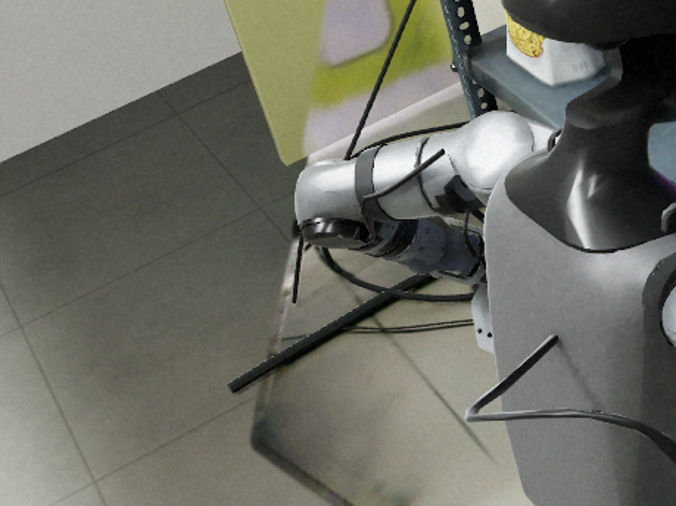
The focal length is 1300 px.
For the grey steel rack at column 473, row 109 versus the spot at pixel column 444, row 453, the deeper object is the spot at pixel column 444, row 453.
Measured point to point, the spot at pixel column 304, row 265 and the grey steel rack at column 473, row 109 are 4.1ft apart.
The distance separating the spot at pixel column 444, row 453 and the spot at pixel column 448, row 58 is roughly 4.2ft.
